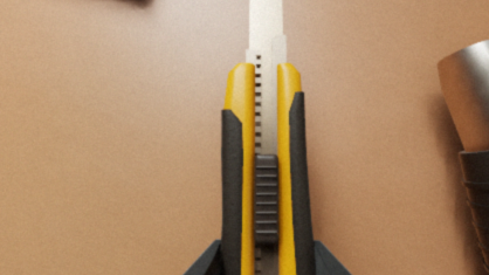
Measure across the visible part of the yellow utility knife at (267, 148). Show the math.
Real size ≈ 3.5 cm
Endpoints: (221, 148), (306, 148)
Size in pixels = 306 − 221 = 85 px
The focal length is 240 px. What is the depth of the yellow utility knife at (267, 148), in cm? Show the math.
Distance from the camera = focal length × real size / size in pixels = 240 × 3.5 / 85 = 9.9 cm
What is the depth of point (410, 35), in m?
0.179
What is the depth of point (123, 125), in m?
0.167
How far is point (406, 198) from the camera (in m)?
0.155
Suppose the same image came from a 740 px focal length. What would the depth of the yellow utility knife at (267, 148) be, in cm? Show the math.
Distance from the camera = focal length × real size / size in pixels = 740 × 3.5 / 85 = 30.5 cm
